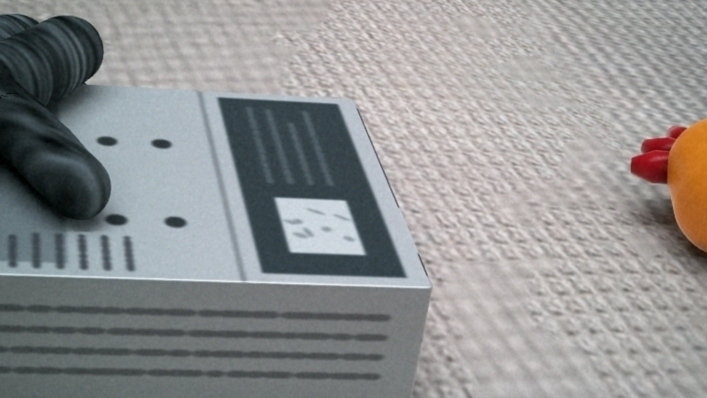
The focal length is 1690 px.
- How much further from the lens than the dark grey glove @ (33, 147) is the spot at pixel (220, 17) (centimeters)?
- about 26 cm
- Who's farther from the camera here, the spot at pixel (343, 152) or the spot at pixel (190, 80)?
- the spot at pixel (190, 80)
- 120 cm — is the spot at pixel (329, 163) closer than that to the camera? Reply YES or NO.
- YES
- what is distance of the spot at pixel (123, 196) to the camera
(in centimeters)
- about 49 cm
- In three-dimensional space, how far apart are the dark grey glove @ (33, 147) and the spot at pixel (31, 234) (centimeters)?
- about 3 cm
